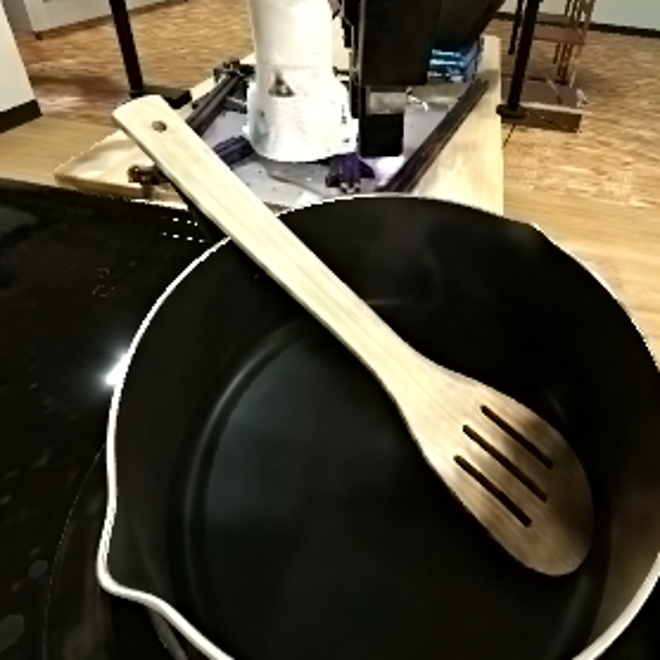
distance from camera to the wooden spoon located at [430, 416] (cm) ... 22.8
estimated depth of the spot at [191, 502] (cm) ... 25.5
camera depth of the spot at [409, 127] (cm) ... 79.9
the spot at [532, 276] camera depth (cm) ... 24.8
